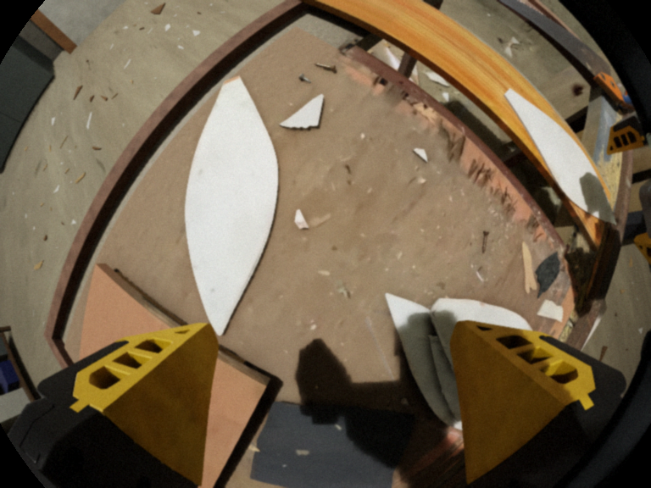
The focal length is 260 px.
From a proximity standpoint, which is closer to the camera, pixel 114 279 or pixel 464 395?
pixel 464 395

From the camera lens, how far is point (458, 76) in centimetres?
19.6

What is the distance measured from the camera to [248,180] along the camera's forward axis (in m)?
0.204

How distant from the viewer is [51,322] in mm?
190

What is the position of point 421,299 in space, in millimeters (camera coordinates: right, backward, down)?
(80, -200, 46)

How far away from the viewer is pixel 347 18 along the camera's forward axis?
204 millimetres

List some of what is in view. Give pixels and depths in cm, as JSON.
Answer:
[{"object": "white petal cutout", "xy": [231, 146], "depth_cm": 20.6}, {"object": "dark sheet", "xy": [345, 453], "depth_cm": 18.7}, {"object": "small white scrap", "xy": [301, 119], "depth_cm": 20.6}, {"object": "wooden board", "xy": [493, 71], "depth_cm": 19.7}]

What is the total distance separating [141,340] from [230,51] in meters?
0.278

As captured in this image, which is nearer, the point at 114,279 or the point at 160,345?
the point at 160,345

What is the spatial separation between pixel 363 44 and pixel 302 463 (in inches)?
18.21

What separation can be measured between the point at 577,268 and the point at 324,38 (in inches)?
15.92

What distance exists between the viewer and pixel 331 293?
0.660 feet

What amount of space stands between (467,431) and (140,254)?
10.88 inches

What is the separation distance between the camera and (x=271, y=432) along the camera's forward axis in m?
0.189

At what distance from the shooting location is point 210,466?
0.545 feet

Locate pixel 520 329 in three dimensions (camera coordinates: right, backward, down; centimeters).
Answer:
(6.8, -6.8, 3.0)

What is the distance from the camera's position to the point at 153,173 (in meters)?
0.209

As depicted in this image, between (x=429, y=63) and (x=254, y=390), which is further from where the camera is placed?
(x=429, y=63)
